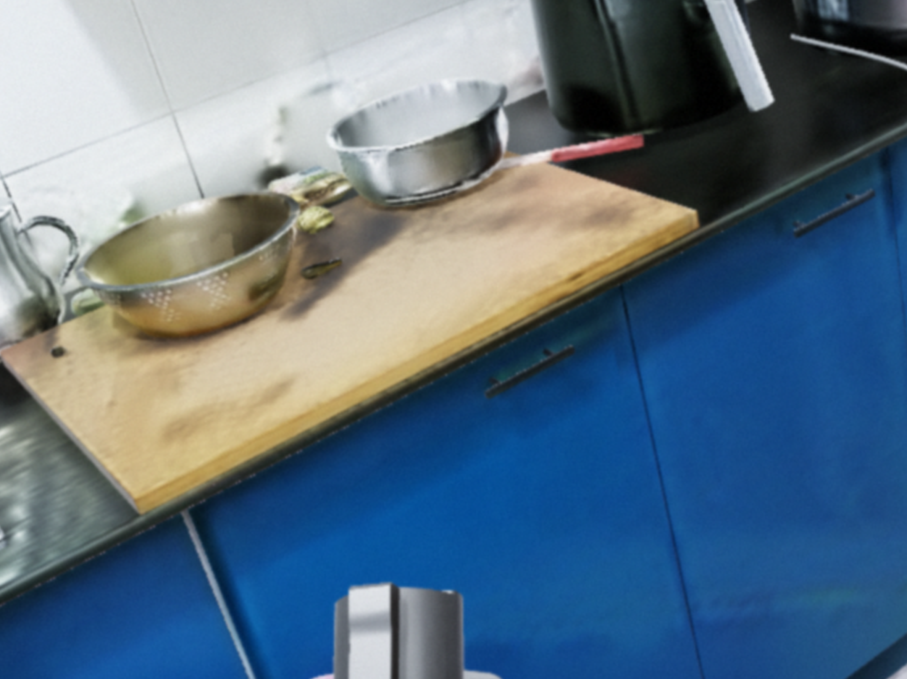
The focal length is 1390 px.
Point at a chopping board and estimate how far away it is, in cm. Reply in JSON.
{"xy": [118, 376], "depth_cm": 134.2}
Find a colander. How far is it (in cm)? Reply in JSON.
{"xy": [192, 291], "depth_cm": 133.1}
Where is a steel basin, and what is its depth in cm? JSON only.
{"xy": [383, 166], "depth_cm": 153.1}
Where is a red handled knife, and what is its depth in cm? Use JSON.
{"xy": [575, 154], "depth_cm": 162.6}
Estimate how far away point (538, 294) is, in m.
1.32
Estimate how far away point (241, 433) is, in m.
1.20
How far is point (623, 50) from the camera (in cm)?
158.7
